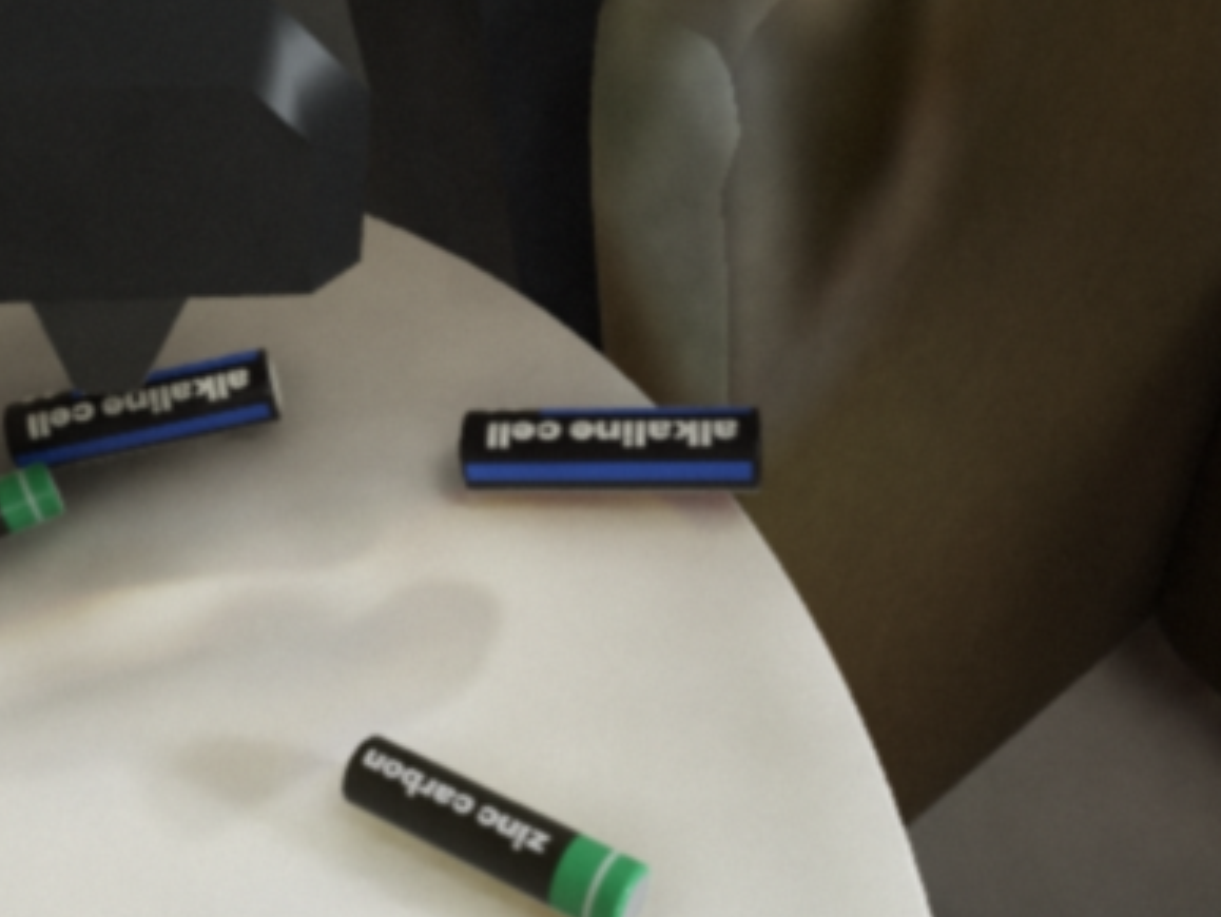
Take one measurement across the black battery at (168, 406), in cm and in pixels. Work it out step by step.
Physical size ≈ 5.0 cm
Opposite edges: (7, 441), (277, 383)
Size in the image = √((277 - 7)² + (441 - 383)²) = 276 px
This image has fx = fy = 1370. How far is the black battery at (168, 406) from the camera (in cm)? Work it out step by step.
Depth = focal length × physical size / size in the image = 1370 × 5.0 / 276 = 24.8 cm
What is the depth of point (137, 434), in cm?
25.0
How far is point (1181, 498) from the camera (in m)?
0.772
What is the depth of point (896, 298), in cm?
47.9
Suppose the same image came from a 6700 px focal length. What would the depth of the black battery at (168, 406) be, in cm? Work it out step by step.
Depth = focal length × physical size / size in the image = 6700 × 5.0 / 276 = 121.4 cm
